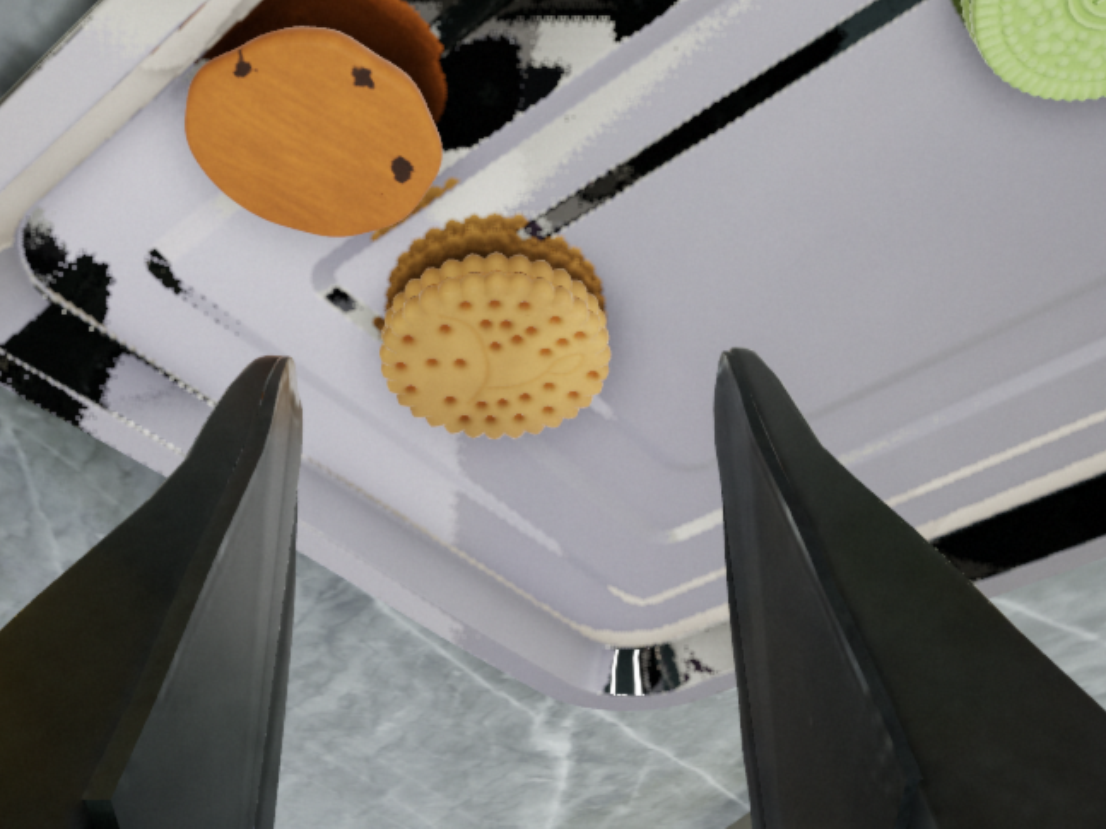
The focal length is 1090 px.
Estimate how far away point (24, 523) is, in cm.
28.8
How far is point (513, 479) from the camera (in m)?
0.27
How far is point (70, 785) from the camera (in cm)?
9.1
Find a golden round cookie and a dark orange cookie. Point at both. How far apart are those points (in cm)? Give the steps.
Golden round cookie: pixel (493, 373), depth ≈ 22.7 cm
Dark orange cookie: pixel (334, 156), depth ≈ 18.7 cm
Difference in the image plane ≈ 4.7 cm
Depth difference = 22.7 − 18.7 = 4.0 cm
Distance = √(difference in the image plane² + depth difference²) = √(4.7² + 4.0²) = 6.2 cm
